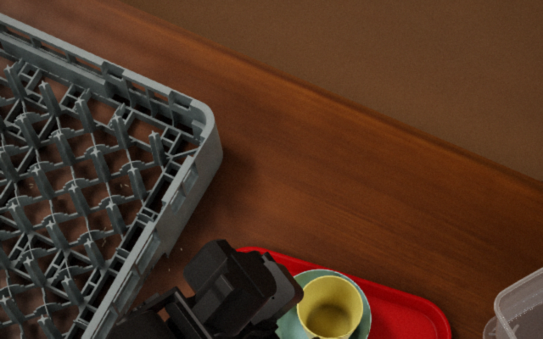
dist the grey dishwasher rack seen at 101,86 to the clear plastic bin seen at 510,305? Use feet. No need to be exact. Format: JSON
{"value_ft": 2}
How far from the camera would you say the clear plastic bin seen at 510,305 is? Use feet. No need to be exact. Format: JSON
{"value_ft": 5}
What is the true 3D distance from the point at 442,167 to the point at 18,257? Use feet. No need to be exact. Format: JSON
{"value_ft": 2}
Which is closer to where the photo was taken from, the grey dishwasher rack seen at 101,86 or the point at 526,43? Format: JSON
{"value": "point at 526,43"}
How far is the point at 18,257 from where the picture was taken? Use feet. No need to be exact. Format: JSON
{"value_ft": 5}
